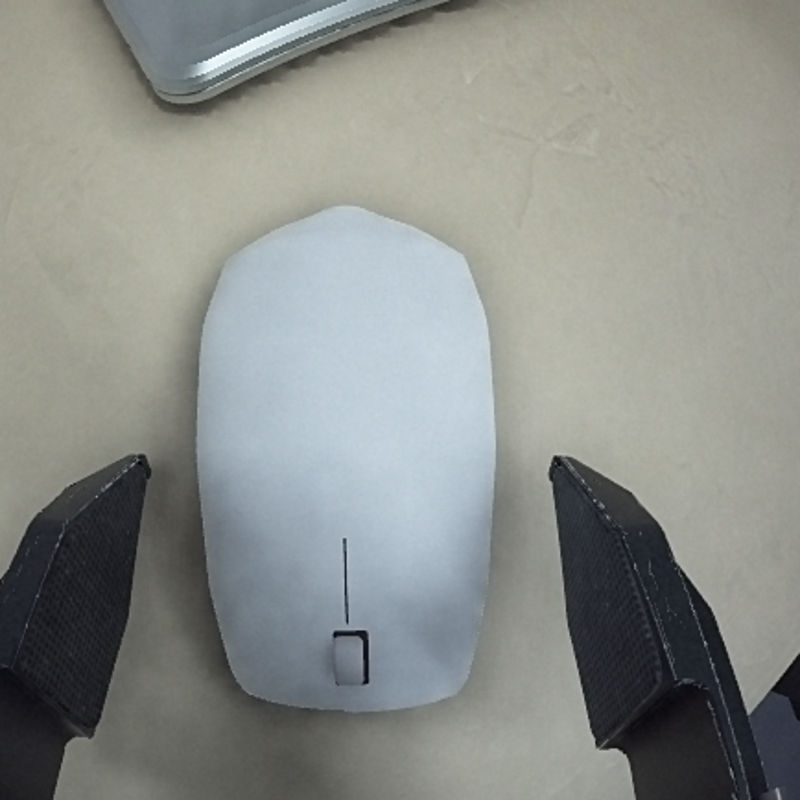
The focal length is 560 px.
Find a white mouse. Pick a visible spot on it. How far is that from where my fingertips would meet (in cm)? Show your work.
Where the fingertips would meet: at (345, 465), depth ≈ 10.6 cm
White mouse: at (369, 376), depth ≈ 10.2 cm
Ahead = object depth - fingertip depth = 10.2 - 10.6 = -0.4 cm
Right of the fingertips ≈ 0.5 cm
Down from the fingertips ≈ -1.7 cm
Distance = √(ahead² + right² + down²) = √((-0.4)² + 0.5² + (-1.7)²) = 1.8 cm
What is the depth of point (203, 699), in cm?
11.8
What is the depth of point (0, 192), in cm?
13.4
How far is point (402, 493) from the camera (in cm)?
10.2
